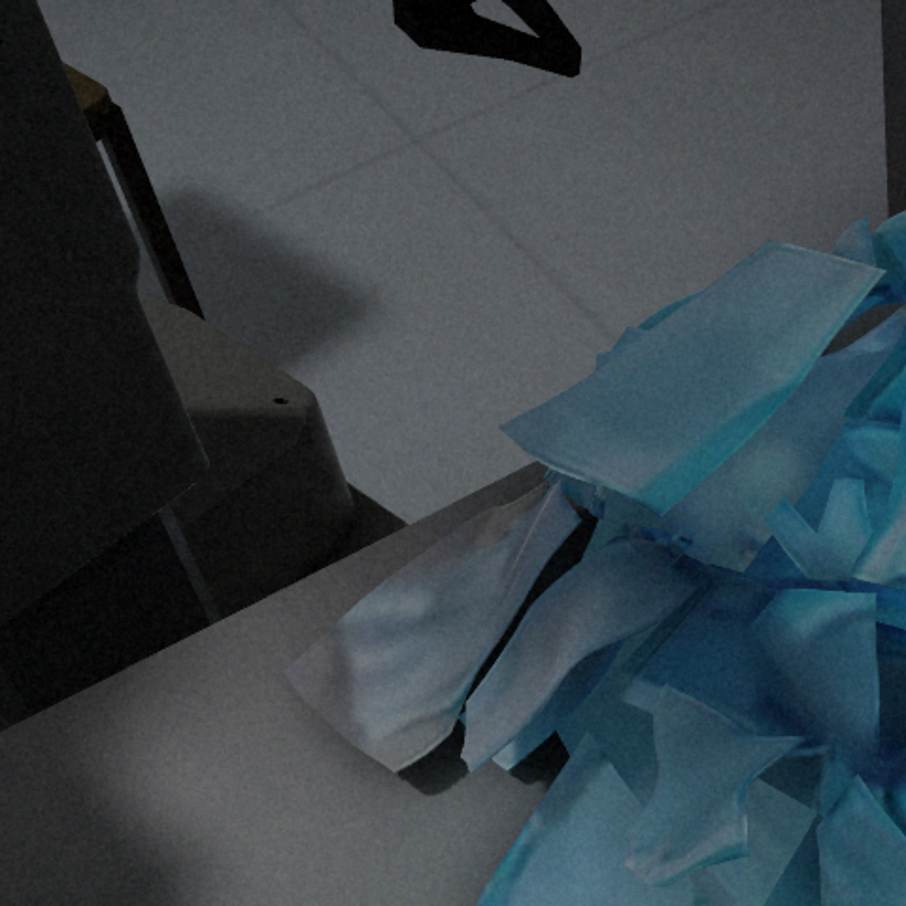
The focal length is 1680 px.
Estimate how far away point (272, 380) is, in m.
1.12
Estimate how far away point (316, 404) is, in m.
1.11
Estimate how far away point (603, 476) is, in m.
0.37
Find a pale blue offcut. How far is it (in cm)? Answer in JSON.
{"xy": [416, 687], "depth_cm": 42.5}
